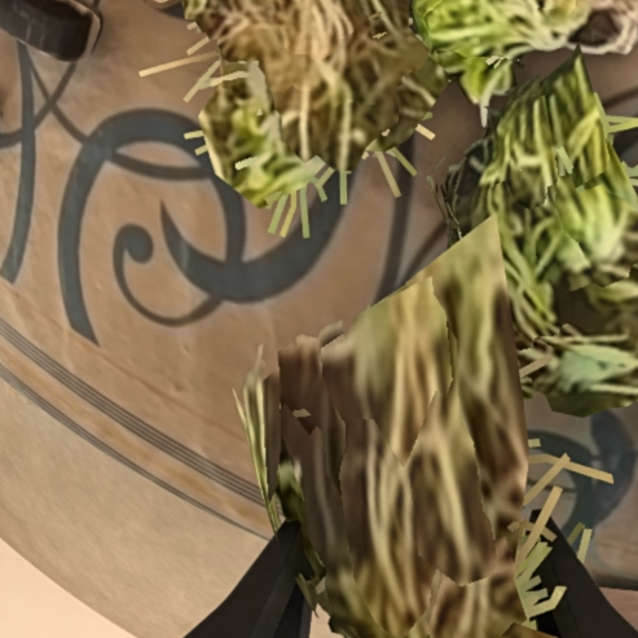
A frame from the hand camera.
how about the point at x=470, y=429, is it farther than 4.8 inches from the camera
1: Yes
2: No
2
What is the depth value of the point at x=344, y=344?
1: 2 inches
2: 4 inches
2
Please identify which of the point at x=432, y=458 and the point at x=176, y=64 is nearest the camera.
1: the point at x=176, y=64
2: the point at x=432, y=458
2
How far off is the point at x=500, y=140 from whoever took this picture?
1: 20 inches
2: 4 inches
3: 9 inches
2
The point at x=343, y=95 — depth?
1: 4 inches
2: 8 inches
1
